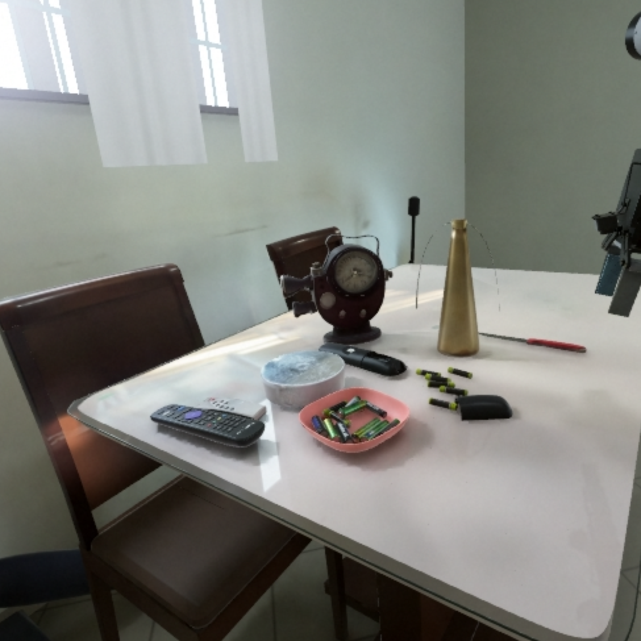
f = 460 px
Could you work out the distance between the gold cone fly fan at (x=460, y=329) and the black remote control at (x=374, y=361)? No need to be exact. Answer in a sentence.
Between the gold cone fly fan at (x=460, y=329) and the black remote control at (x=374, y=361), the distance is 17 cm.
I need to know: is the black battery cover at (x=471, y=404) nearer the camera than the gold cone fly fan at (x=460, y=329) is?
Yep.
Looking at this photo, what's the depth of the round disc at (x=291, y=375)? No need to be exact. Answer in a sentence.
Seen from the camera, the round disc at (x=291, y=375) lies at a depth of 74 cm.
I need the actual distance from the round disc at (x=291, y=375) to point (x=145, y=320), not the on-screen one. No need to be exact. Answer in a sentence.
The Euclidean distance from the round disc at (x=291, y=375) to point (x=145, y=320) measures 54 cm.
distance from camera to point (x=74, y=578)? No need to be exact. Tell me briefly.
The depth at point (x=74, y=578) is 124 cm.
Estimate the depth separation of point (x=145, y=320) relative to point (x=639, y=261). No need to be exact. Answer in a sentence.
From the viewpoint, point (x=145, y=320) is farther than point (x=639, y=261) by approximately 60 cm.
